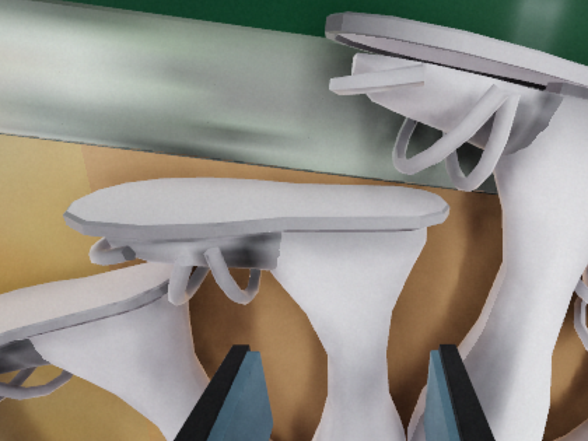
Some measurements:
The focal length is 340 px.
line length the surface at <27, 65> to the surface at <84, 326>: 3 inches
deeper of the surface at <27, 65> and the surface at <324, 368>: The surface at <324, 368>
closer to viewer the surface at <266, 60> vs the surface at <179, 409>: The surface at <266, 60>
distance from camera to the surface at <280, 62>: 4 inches
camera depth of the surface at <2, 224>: 5 inches
